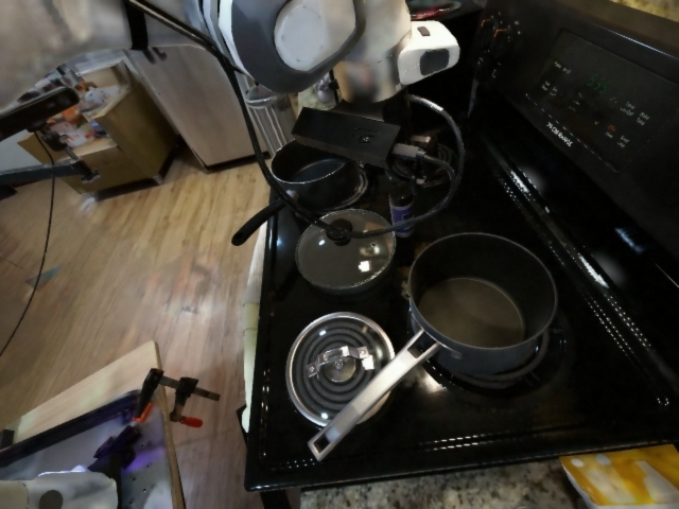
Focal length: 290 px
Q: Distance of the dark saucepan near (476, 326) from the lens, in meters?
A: The camera is 0.449 m from the dark saucepan near (476, 326).
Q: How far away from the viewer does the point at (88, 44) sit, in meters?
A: That's 0.240 m.
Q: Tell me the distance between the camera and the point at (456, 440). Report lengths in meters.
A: Estimated at 0.380 m.
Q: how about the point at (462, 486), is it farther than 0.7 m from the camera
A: No.
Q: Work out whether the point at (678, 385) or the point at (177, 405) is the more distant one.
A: My answer is the point at (177, 405).
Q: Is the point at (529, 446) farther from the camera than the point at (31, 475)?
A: No.
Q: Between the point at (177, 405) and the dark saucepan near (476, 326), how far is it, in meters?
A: Approximately 0.716 m.
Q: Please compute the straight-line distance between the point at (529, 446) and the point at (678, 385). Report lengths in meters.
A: Somewhere around 0.199 m.
